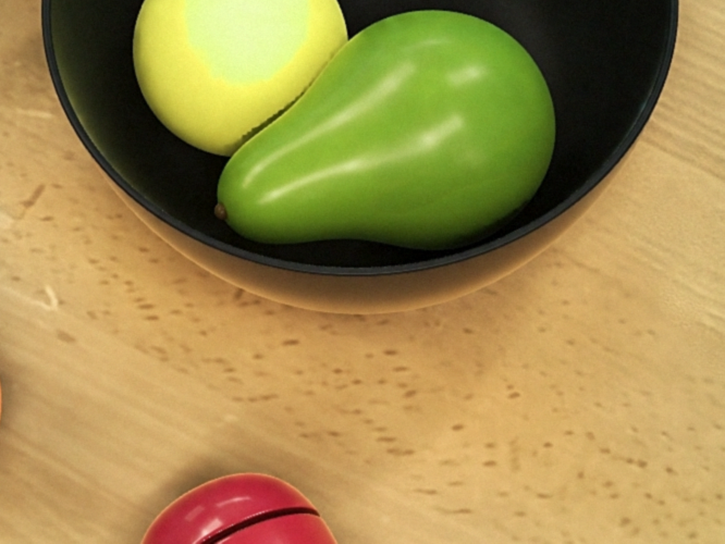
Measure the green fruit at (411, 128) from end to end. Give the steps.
Actual span ≈ 7.7 cm
Endpoints: (270, 124), (555, 134)
Span in pixels = √((555 - 270)² + (134 - 124)²) = 285 px
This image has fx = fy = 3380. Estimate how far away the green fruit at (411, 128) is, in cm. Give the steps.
Distance = focal length × actual span / span in pixels = 3380 × 7.7 / 285 = 91.3 cm
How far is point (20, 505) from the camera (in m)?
0.912
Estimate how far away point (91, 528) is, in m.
0.908
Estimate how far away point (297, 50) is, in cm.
91.6
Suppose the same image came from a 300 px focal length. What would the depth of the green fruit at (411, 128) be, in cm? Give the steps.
Distance = focal length × actual span / span in pixels = 300 × 7.7 / 285 = 8.1 cm
